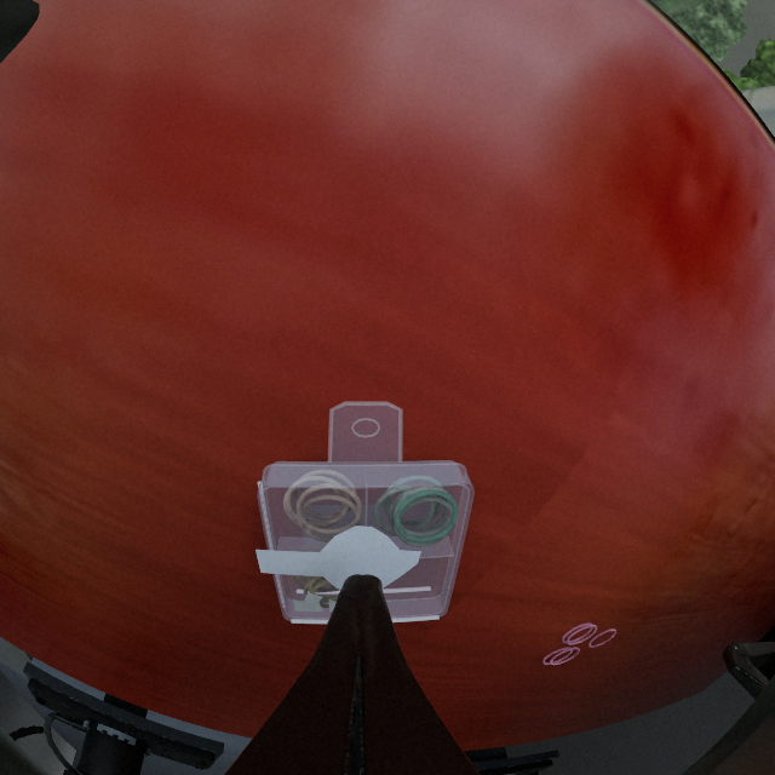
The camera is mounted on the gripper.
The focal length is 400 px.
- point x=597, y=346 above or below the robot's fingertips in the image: above
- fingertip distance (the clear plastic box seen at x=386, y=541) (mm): 25
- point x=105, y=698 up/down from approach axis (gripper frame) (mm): down: 292
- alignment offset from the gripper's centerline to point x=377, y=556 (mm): right: 4 and down: 14
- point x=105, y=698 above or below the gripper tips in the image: below
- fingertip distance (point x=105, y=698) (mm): 399
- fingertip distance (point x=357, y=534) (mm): 23
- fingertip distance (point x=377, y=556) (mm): 27
